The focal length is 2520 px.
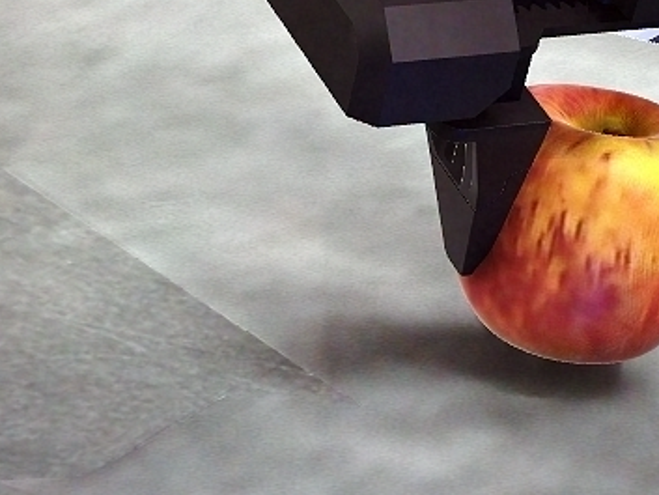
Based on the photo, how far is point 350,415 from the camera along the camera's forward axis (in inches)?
25.95

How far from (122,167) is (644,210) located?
22.9 centimetres

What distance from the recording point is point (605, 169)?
2.101ft

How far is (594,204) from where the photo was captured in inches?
25.21

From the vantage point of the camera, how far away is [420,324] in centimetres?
71.6

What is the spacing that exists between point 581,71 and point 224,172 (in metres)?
0.18

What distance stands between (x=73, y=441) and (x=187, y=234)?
5.63 inches

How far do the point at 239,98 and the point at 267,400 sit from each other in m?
0.24

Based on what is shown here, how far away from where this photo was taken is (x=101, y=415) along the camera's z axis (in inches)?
25.61

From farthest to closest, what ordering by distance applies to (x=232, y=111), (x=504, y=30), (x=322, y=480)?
(x=232, y=111), (x=322, y=480), (x=504, y=30)

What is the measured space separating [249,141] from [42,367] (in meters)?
0.19

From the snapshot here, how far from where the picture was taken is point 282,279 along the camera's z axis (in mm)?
740

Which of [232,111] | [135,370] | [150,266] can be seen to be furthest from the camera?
[232,111]

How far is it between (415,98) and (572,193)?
0.249 feet

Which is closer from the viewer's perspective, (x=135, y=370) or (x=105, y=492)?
(x=105, y=492)

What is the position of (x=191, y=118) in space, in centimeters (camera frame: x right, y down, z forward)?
(-4.7, -4.4, 86.3)

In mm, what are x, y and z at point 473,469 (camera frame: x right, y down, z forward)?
(36, 56, 635)

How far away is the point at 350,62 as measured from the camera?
1.900 ft

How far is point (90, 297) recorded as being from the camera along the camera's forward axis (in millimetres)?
719

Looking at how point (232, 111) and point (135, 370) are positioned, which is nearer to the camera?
point (135, 370)

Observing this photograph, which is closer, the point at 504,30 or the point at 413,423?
the point at 504,30

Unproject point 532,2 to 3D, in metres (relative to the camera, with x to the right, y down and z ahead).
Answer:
(0.049, -0.059, 0.614)

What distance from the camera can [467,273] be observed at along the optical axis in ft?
2.18
